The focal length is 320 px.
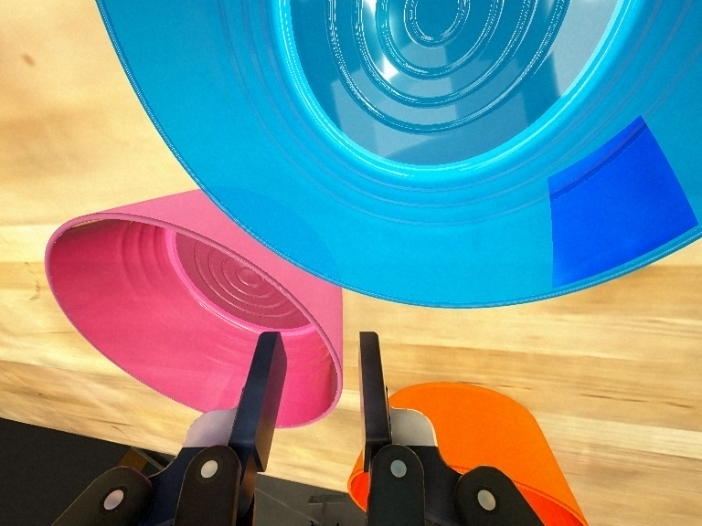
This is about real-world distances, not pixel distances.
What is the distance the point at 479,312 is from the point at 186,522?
0.126 meters

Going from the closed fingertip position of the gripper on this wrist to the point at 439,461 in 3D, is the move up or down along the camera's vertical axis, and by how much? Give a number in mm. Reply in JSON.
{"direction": "down", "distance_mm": 18}

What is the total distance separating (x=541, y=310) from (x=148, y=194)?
0.184m

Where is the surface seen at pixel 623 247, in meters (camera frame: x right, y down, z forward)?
(0.055, -0.003, 0.064)

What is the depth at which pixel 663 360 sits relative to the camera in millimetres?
138

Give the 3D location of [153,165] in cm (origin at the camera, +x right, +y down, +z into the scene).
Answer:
(-8.6, -4.2, 13.7)

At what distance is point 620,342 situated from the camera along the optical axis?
0.137 meters

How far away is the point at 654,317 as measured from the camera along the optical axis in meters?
0.126

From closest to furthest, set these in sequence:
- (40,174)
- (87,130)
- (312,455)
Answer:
(87,130)
(40,174)
(312,455)

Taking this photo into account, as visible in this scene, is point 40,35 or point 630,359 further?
point 630,359

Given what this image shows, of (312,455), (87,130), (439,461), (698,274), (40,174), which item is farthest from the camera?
(312,455)

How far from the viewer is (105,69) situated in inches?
4.55

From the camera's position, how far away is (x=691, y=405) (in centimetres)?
15.0

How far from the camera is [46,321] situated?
0.254 m

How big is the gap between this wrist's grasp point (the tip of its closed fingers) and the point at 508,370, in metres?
0.107

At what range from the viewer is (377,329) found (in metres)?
0.168

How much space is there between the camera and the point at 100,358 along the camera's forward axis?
274 mm

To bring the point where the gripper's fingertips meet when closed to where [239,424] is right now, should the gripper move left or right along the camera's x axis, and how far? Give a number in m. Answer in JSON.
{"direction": "left", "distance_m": 0.018}

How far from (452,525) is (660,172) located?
0.280 feet

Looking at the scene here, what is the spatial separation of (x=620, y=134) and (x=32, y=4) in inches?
7.22

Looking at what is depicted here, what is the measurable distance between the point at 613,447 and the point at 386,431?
18.7cm

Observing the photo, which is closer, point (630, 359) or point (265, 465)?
point (265, 465)

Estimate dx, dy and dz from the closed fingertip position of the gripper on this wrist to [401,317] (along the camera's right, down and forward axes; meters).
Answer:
(0.036, -0.004, 0.042)

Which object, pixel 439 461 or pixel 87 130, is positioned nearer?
pixel 439 461

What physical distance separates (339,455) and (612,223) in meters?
0.288

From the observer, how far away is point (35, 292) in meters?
0.229

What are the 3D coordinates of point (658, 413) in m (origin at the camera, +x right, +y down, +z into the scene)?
(0.154, 0.075, 0.158)
